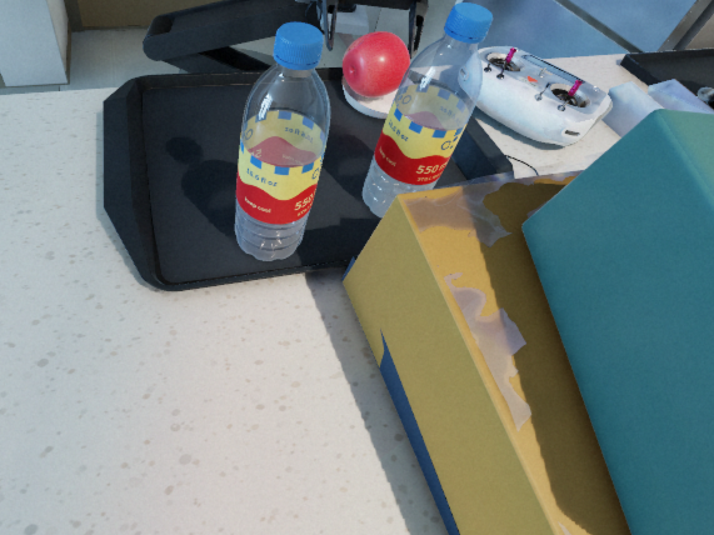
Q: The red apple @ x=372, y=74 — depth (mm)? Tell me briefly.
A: It's 545 millimeters away.
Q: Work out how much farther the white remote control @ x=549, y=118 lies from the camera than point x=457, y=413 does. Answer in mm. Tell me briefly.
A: About 273 millimeters.
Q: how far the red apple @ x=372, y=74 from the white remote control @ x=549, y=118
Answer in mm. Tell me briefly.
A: Somewhere around 214 millimeters.
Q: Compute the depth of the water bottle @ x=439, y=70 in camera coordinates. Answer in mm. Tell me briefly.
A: Somewhere near 353 millimeters.
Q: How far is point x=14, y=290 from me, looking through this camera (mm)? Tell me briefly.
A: Estimated at 341 millimeters.
